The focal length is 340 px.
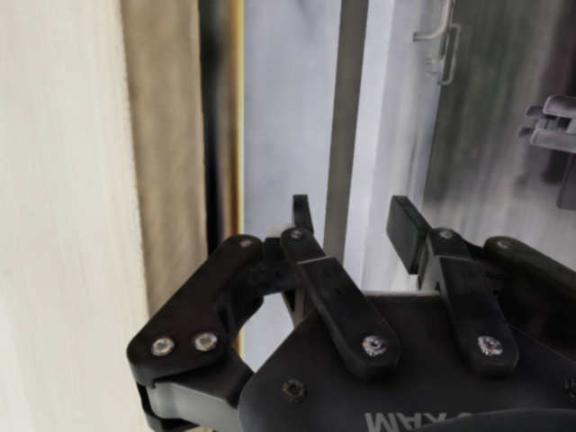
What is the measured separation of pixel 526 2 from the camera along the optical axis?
2.283 feet

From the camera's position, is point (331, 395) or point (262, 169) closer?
point (331, 395)

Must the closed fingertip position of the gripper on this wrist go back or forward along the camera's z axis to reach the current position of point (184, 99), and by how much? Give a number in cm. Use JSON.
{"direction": "back", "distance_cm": 3.7}

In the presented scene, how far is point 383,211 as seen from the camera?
320 mm

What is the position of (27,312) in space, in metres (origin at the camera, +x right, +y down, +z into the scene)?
(-0.160, 0.060, 0.207)

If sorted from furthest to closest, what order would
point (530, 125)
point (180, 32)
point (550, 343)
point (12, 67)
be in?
point (530, 125) → point (12, 67) → point (180, 32) → point (550, 343)

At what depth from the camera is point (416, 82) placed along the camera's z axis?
0.337m

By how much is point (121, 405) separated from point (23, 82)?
15.9cm

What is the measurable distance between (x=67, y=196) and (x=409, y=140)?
32.2 centimetres

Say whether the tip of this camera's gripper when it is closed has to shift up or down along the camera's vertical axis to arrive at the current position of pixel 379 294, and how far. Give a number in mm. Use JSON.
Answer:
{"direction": "down", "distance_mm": 26}

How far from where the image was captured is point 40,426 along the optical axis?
247mm

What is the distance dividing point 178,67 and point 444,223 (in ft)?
2.878

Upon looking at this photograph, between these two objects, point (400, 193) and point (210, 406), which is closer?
point (210, 406)

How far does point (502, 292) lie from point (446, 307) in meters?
0.043

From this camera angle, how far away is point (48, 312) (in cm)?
19.1

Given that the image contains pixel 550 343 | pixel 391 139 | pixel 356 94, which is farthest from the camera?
pixel 356 94

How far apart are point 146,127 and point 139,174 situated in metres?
0.017

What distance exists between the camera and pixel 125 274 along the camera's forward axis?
0.461 ft

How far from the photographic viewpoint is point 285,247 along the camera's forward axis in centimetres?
11.7

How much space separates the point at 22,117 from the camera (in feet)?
0.504

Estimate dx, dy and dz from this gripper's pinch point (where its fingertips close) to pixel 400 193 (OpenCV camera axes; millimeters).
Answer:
(95, -22, 202)

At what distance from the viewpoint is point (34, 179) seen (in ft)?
0.531

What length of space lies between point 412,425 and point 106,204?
0.128m

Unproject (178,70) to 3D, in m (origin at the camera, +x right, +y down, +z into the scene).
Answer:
(-0.042, -0.056, 0.130)

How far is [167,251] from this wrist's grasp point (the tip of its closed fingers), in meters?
0.088

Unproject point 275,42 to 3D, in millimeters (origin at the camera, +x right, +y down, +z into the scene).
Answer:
(-7, -98, 190)

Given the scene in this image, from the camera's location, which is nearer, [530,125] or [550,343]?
[550,343]
